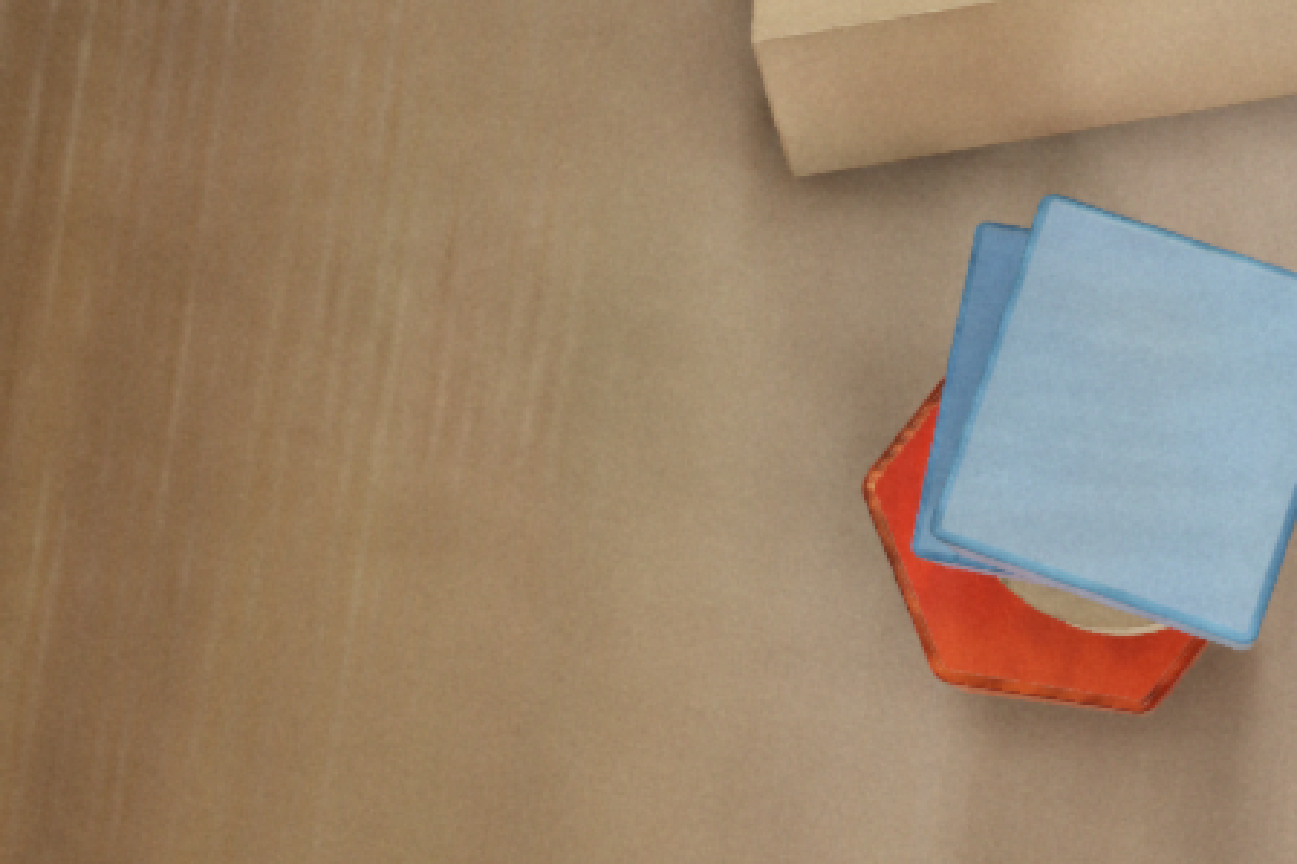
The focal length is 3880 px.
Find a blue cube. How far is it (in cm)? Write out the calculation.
Location: (1073, 434)
Endpoints: (1087, 598), (1205, 243)
Apparent span = √((1205 - 1087)² + (598 - 243)²) = 374 px
True span ≈ 3.0 cm
Depth = focal length · true span / apparent span = 3880 · 3.0 / 374 = 31.1 cm
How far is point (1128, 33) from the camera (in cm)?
42.6
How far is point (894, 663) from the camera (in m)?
0.441
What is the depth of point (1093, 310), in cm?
31.0
